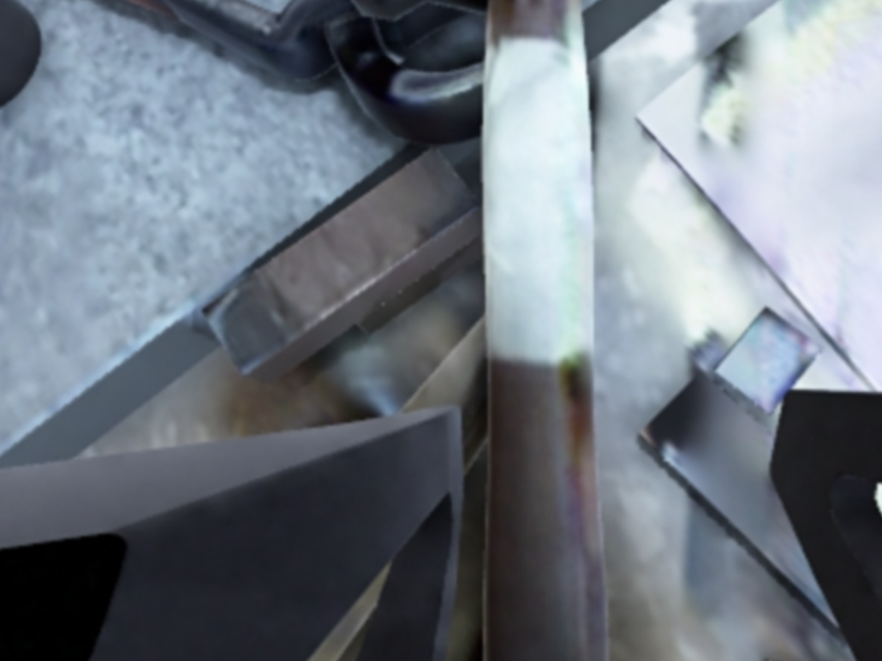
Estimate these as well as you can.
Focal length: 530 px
Straight-line range from the fingertips to the hammer located at (537, 6): 9.1 centimetres.
Out of the small metal block located at (289, 299) and the surface at (818, 1), the TCP is closer to the small metal block located at (289, 299).
